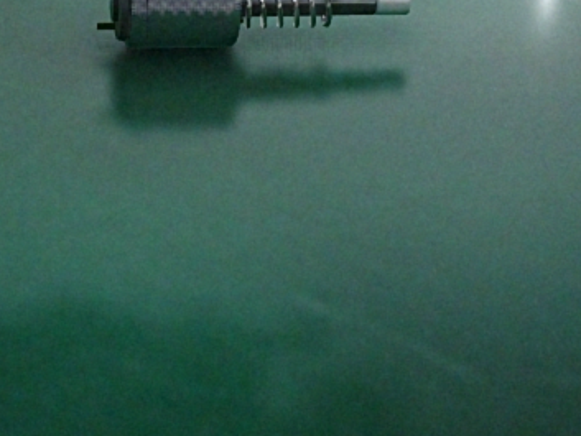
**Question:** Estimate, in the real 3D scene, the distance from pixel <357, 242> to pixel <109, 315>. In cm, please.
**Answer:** 6.8cm.

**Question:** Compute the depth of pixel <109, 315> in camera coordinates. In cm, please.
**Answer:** 49.0cm.

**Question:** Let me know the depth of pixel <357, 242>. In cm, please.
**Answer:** 52.7cm.

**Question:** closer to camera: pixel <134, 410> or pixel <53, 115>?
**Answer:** Pixel <134, 410>.

